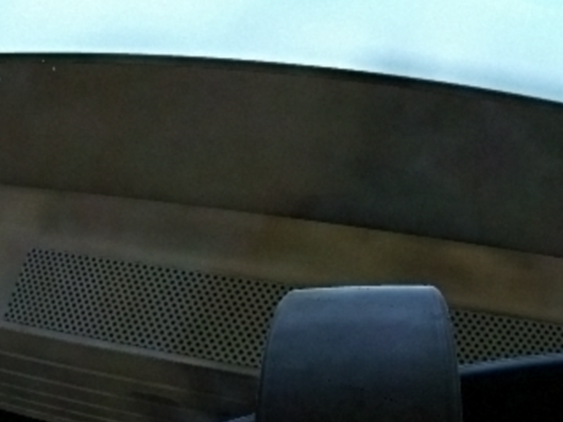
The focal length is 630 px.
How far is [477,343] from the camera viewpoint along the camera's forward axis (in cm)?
39.3

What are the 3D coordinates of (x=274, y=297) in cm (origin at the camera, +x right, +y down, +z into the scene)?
(-0.5, 5.8, 42.4)

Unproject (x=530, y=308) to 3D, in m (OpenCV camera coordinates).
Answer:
(0.170, 0.064, 0.403)

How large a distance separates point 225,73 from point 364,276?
0.172 metres

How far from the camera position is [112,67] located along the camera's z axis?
0.355 m

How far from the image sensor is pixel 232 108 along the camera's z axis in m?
0.366

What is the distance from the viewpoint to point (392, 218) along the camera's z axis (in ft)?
1.407

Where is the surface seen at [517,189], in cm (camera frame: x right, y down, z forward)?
(14.5, -1.5, 36.9)

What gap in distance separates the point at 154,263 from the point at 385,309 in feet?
1.119

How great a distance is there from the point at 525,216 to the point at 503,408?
0.302 m

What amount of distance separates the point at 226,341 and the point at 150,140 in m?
0.142

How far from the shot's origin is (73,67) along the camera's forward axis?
14.20 inches

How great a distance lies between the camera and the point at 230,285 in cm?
43.2

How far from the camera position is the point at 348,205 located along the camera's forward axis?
428mm

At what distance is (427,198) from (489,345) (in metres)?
0.105

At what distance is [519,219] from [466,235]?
4.3cm

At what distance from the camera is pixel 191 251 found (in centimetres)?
45.1

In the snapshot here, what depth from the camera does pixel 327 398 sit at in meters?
0.107
